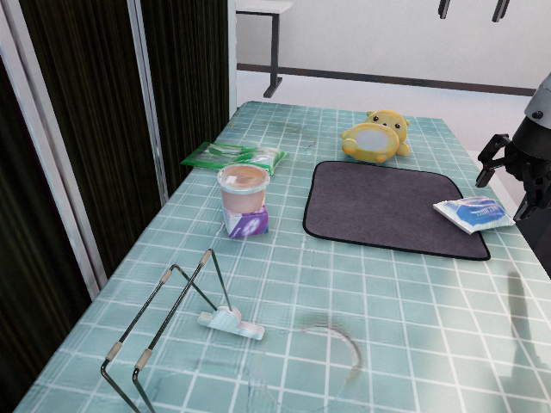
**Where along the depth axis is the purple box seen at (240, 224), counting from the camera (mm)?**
587mm

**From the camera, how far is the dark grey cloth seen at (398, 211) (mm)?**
680mm

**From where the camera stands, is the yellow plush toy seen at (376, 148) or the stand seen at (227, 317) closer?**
The stand

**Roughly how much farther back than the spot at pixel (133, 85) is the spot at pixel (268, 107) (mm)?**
190mm

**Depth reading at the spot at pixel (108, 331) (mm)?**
442mm

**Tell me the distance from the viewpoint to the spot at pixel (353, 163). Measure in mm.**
835mm

